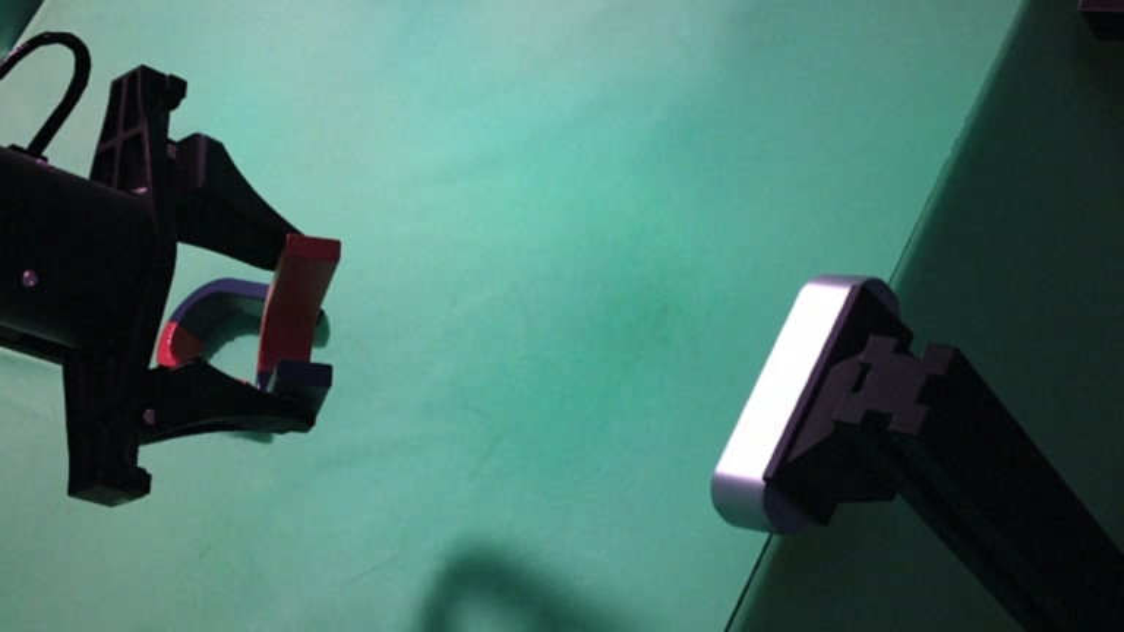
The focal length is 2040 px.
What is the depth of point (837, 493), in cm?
61.9
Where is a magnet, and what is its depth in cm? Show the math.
Location: (306, 284)
Endpoints: (291, 399), (309, 235)
Apparent size = √((309 − 291)² + (399 − 235)²) = 165 px
Physical size ≈ 6.1 cm
Depth = focal length × physical size ÷ apparent size = 2040 × 6.1 ÷ 165 = 75.4 cm
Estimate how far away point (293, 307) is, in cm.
80.0
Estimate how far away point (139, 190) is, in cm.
72.7
